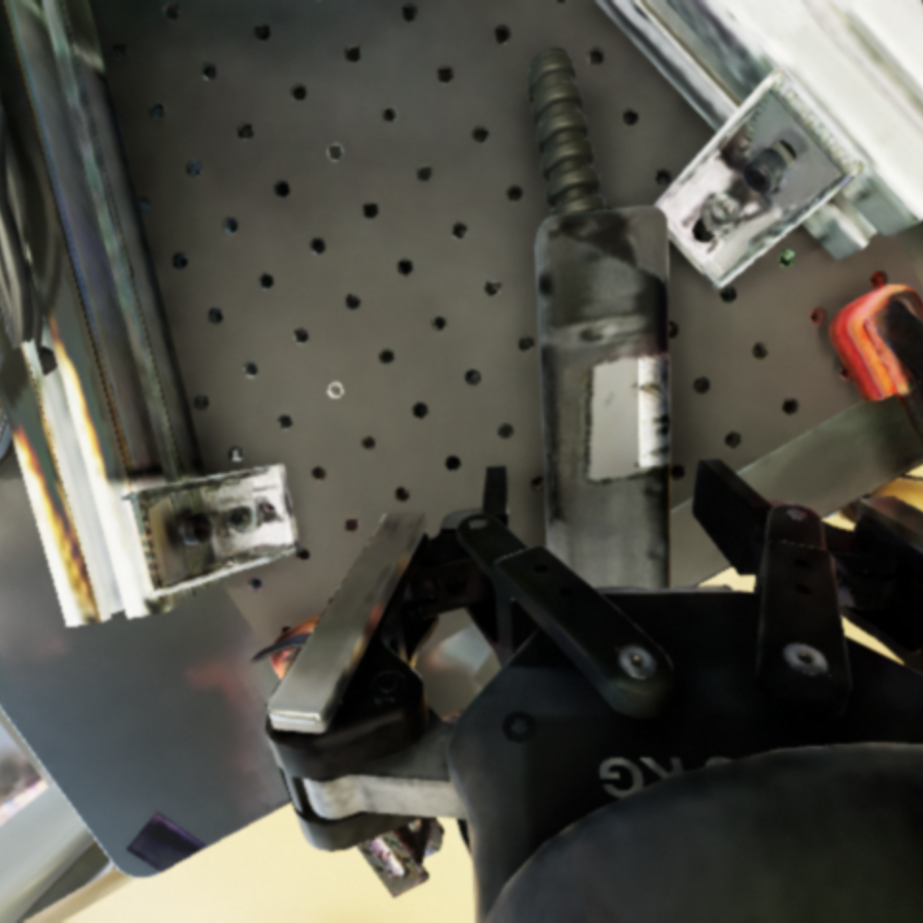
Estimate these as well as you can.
[request] Is the spot at pixel <868, 379> on the gripper's right or left side?
[reply] right
[request] Distance, please: fingertips to the spot at pixel <108, 635>.
[reply] about 9.4 inches
[request] Looking at the wrist feed, should the fingers be moved up or down to point at the spot at pixel <504, 62>?
[reply] up
